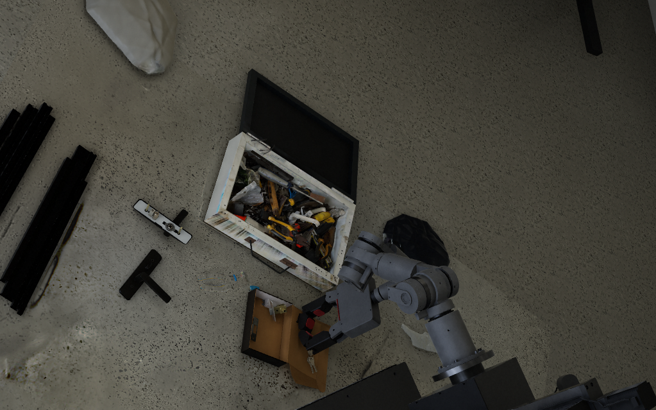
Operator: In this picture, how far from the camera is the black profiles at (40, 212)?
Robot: 3.41 meters.
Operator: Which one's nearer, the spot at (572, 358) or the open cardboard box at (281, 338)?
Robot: The open cardboard box at (281, 338).
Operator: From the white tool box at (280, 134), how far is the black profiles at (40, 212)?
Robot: 0.95 meters.
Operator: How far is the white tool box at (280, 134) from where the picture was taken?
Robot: 4.07 meters.
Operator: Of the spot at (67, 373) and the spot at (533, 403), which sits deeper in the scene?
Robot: The spot at (67, 373).
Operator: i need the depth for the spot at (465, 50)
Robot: 4.98 meters.
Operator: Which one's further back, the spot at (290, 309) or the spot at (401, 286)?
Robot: The spot at (290, 309).
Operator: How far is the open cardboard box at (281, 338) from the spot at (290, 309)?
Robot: 0.09 meters.
